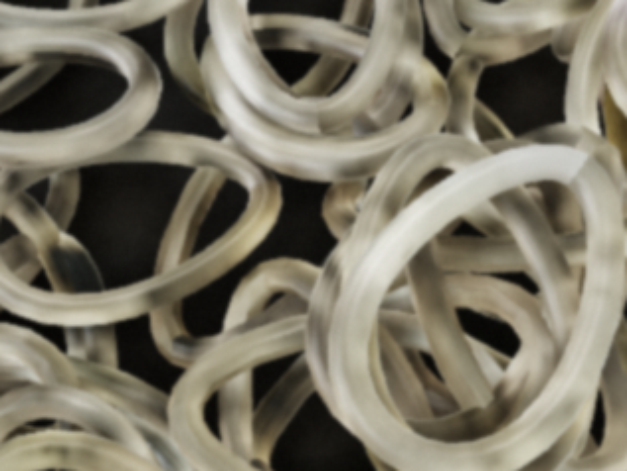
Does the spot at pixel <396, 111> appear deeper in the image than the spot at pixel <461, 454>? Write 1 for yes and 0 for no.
1
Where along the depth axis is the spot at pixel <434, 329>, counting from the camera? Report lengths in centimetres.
10.6
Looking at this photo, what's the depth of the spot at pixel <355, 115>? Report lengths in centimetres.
12.2
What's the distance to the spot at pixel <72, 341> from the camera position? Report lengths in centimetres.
11.9
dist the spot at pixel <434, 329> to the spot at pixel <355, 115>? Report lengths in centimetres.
2.6
